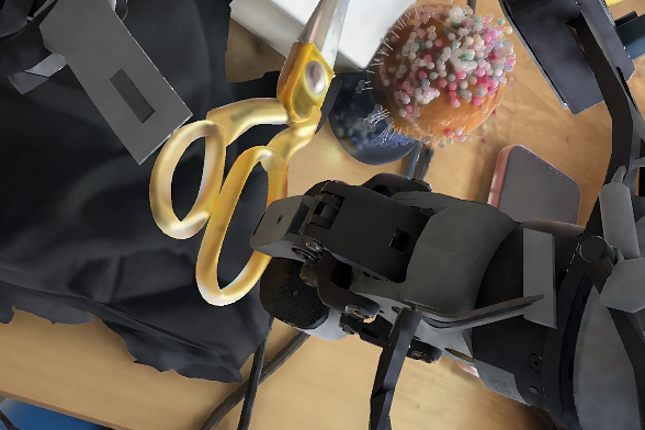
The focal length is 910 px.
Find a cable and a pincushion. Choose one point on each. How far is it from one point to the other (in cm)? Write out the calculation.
Cable: pixel (298, 340), depth ≈ 51.8 cm
Pincushion: pixel (415, 74), depth ≈ 49.9 cm
Offset across the image ≈ 16.3 cm
Depth offset = 51.8 - 49.9 = 1.9 cm
Total distance = sqrt(offset across the image^2 + depth offset^2) = sqrt(16.3^2 + 1.9^2) = 16.4 cm
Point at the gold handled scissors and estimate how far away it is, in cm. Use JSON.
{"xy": [296, 102], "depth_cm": 37.5}
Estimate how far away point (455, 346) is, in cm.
30.1
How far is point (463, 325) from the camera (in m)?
0.25
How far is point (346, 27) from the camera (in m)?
0.49
